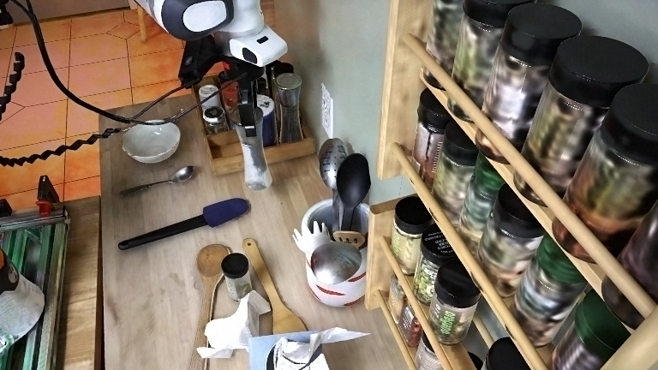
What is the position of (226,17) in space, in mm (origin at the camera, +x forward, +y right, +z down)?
(780, -158, -259)

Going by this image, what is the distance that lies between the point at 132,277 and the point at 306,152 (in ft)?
1.676

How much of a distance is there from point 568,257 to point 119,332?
2.856 ft

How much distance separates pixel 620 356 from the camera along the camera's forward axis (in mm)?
264

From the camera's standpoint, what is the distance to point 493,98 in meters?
0.354

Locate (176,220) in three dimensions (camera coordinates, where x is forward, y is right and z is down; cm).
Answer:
(115.2, -34.8, 8.1)

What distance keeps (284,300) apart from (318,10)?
22.78 inches

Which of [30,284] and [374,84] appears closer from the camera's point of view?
[374,84]

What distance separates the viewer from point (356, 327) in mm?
970

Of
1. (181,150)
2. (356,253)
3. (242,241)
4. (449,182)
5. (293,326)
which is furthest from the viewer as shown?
(181,150)

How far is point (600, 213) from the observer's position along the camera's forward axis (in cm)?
28.9

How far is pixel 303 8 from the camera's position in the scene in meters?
1.098

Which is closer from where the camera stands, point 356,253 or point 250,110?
point 356,253

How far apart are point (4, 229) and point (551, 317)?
1121 millimetres

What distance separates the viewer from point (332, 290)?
3.118 feet

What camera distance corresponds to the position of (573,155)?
0.314 metres

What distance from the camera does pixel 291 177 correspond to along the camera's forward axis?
124.8 cm
